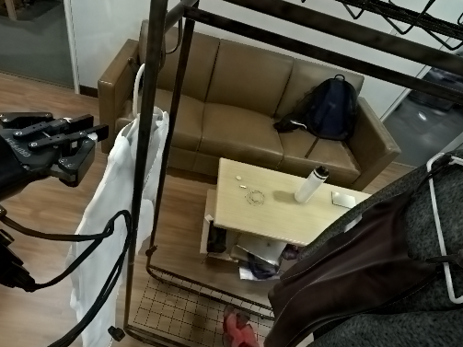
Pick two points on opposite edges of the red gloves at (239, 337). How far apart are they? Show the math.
True span ≈ 15.9 cm
Opposite edges: (222, 344), (253, 332)
Span in pixels = √((253 - 222)² + (344 - 332)²) = 33 px
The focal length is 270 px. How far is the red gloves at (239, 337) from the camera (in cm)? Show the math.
Depth = focal length · true span / span in pixels = 270 · 15.9 / 33 = 130.1 cm
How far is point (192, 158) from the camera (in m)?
1.94
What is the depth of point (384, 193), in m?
0.81
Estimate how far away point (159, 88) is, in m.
2.13
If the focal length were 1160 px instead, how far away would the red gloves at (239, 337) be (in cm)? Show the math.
Depth = focal length · true span / span in pixels = 1160 · 15.9 / 33 = 558.9 cm
